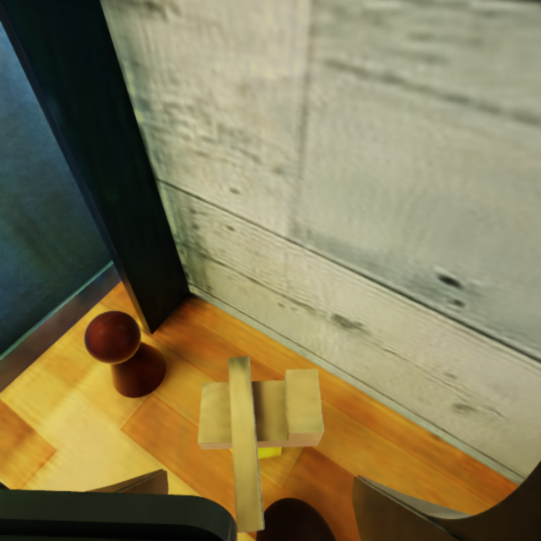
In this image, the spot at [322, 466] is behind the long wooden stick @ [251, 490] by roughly 3 inches.
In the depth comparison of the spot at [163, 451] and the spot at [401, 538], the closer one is the spot at [401, 538].
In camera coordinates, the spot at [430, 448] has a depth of 9 inches.
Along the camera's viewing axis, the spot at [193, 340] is 11 inches out.
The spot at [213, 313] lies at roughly 12 inches from the camera.
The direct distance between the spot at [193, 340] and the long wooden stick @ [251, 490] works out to 6 inches.
